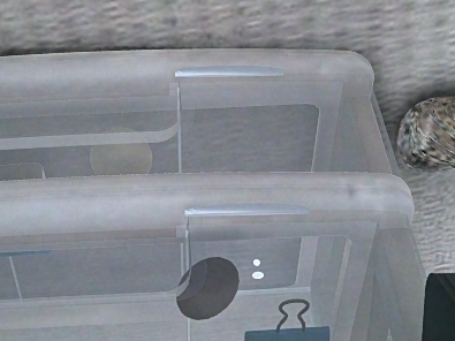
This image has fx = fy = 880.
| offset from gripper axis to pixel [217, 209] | right by 0.3 inches, down by 0.6 inches |
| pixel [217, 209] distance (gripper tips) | 4.5 inches |
